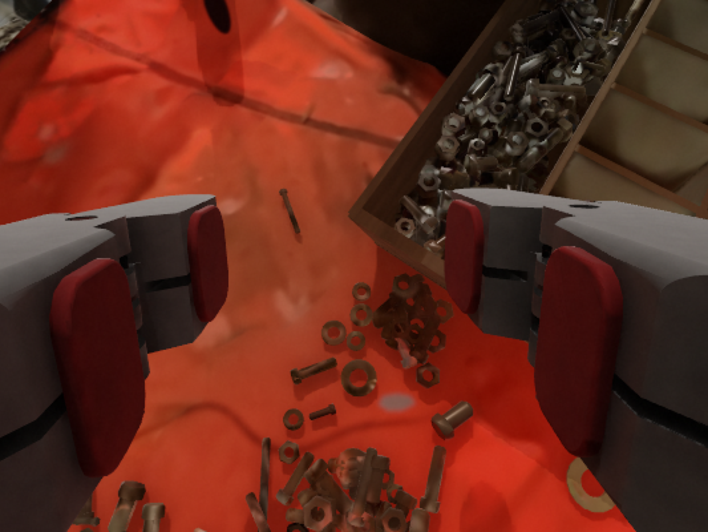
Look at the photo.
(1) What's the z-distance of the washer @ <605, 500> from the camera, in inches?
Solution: 7.7 in
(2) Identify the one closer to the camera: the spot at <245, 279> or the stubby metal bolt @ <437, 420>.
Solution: The stubby metal bolt @ <437, 420>
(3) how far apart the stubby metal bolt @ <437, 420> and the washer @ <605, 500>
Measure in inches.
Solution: 3.2 in
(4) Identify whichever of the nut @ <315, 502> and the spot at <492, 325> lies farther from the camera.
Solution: The nut @ <315, 502>
